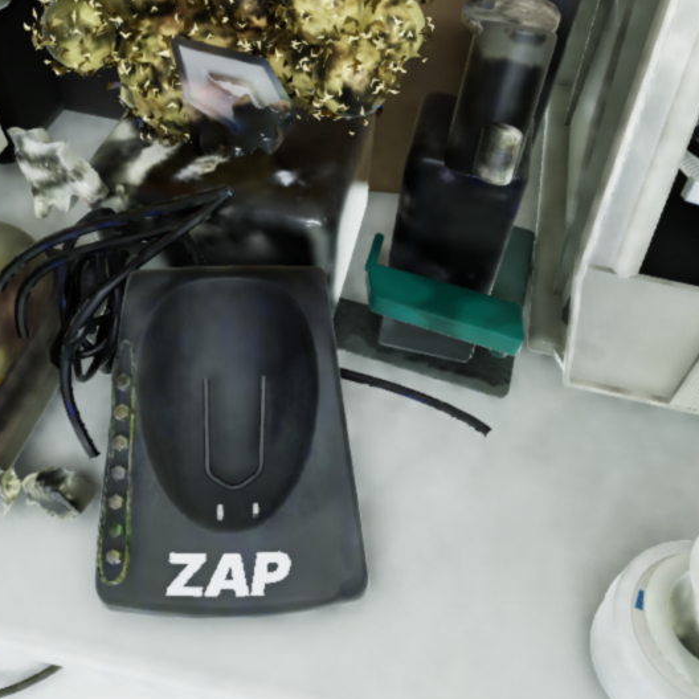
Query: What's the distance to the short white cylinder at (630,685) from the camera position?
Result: About 20.7 cm.
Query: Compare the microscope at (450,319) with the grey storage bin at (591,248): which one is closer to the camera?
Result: Going with the grey storage bin.
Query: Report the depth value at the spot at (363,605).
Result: Its depth is about 23.8 cm.
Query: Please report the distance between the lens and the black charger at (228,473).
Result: Depth: 23.3 cm.
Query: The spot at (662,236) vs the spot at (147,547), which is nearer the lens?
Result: The spot at (147,547).
